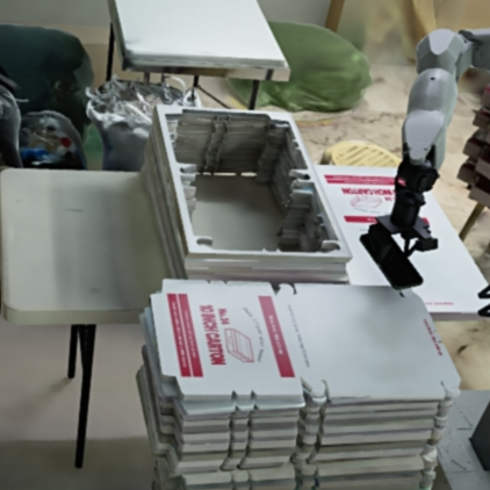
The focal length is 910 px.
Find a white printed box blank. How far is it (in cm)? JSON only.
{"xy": [206, 358], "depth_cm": 180.8}
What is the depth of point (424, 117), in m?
1.956
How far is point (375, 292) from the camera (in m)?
2.053
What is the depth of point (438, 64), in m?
2.076
